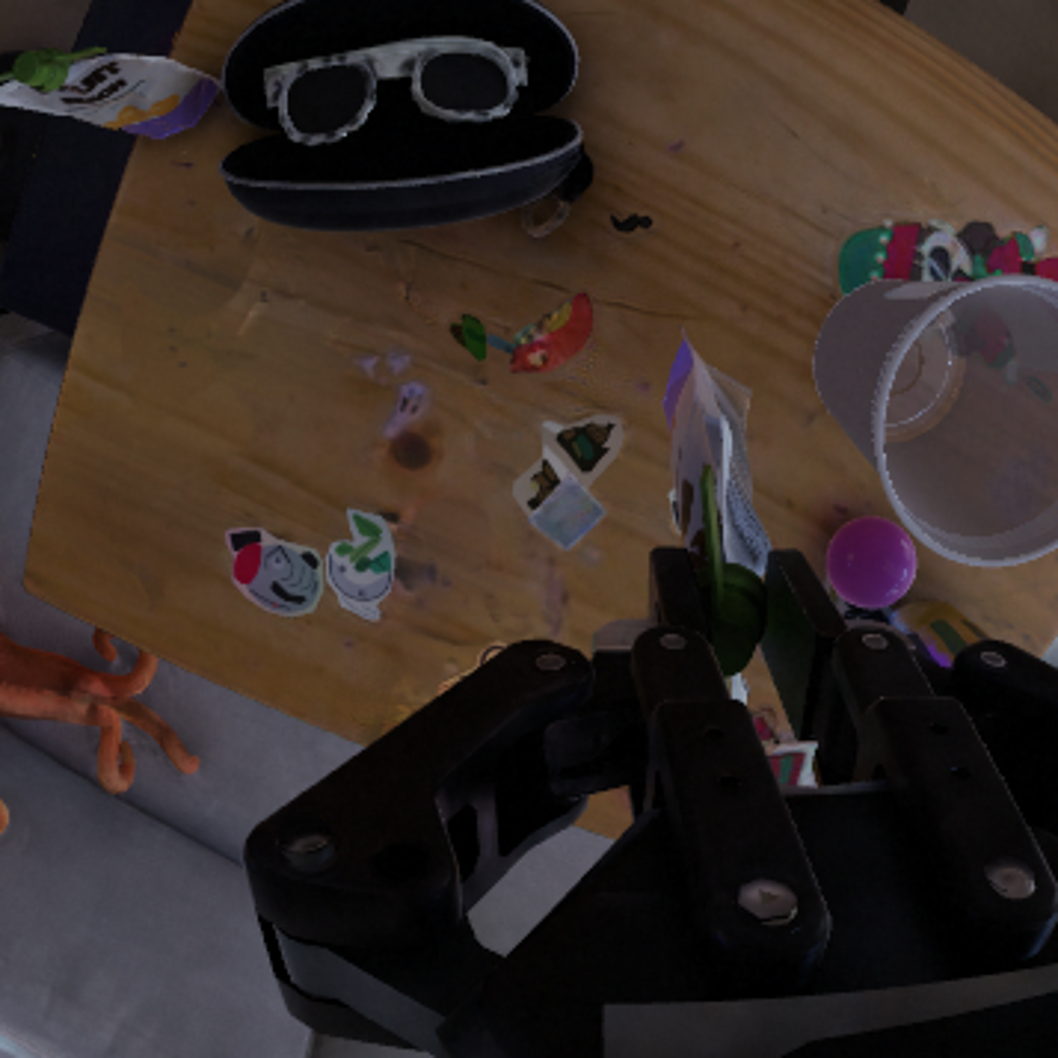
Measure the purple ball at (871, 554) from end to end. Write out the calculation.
Real span ≈ 4.7 cm
Edges: (871, 515), (871, 607)
Span in pixels = 607 - 515 = 92 px
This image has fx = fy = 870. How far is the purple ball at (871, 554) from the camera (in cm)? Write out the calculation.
Distance from the camera = focal length * real span / span in pixels = 870 * 4.7 / 92 = 44.4 cm
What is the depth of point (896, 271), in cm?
40.7
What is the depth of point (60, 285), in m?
0.906
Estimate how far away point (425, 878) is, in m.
0.081
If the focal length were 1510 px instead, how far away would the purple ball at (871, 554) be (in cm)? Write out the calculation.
Distance from the camera = focal length * real span / span in pixels = 1510 * 4.7 / 92 = 77.1 cm
